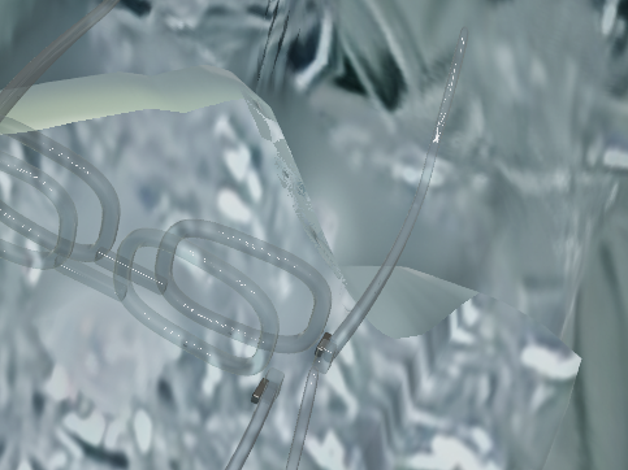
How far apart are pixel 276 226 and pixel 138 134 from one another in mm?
59

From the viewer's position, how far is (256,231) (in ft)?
2.30

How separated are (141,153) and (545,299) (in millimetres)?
145

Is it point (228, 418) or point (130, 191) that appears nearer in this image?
point (228, 418)

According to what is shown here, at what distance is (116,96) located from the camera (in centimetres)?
72.7

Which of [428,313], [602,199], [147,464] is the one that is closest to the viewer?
[147,464]

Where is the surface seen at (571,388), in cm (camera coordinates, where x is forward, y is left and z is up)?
(66.4, -8.2, -4.9)

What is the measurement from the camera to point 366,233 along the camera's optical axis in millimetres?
716

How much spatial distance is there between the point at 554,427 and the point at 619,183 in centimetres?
15.8

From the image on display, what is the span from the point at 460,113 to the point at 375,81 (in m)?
0.03

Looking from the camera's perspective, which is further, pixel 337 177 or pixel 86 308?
pixel 337 177

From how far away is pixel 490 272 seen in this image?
2.260ft

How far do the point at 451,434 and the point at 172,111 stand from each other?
6.32 inches

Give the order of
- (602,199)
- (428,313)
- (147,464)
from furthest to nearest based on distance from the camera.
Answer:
(602,199) > (428,313) > (147,464)

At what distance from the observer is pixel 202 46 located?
0.75m

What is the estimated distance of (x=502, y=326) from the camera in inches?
26.36

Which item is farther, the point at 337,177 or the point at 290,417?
the point at 337,177

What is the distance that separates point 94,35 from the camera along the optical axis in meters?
0.75

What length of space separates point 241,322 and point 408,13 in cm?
17.4

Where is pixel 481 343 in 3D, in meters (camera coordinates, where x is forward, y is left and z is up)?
(0.665, -0.053, -0.034)

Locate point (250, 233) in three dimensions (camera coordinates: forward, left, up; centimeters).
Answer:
(70.0, 2.1, 0.1)

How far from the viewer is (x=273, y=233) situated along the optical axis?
0.70 m

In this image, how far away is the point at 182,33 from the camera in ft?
2.47
